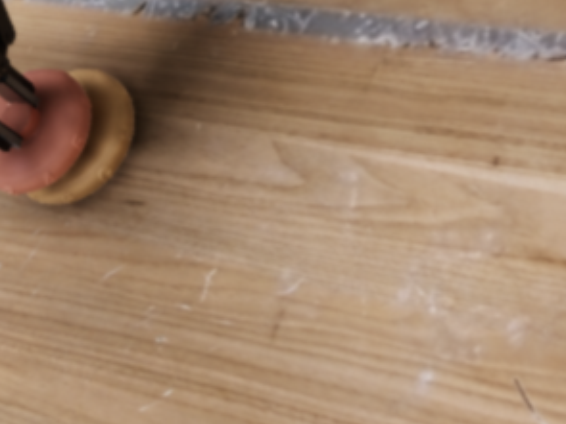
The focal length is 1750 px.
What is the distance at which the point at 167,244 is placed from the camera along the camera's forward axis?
3.474 feet

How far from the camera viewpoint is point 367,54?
1.042 metres

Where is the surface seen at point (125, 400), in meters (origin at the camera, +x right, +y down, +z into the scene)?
(-0.093, 0.111, 1.027)

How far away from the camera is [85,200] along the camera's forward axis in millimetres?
1107

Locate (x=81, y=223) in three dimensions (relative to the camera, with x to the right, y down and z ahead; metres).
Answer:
(-0.128, 0.007, 1.101)

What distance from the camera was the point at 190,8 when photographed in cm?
112.9

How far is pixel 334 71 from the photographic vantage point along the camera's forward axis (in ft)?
3.443

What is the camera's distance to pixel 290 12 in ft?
3.562

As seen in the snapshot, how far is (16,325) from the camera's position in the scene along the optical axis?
1093 millimetres

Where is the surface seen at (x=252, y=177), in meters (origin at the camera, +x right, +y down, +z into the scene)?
(-0.018, -0.021, 1.048)

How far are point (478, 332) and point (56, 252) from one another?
0.994ft

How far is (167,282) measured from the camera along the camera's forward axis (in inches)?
41.21

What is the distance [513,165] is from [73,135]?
0.280 meters

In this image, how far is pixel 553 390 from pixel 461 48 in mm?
220

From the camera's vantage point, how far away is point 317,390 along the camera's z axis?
96.4 centimetres
